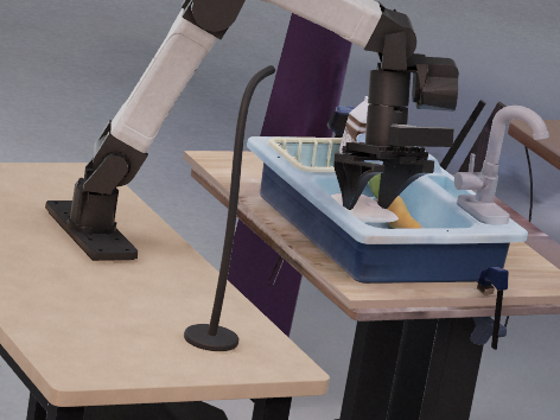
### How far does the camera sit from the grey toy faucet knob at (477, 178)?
roughly 3.70 metres

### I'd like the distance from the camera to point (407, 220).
roughly 3.72 metres

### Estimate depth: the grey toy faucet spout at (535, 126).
roughly 3.65 metres

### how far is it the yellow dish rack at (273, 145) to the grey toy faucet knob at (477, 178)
roughly 0.32 metres

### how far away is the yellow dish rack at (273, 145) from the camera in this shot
roughly 3.84 metres

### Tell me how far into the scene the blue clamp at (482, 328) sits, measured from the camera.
roughly 3.65 metres

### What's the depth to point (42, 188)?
roughly 3.86 metres

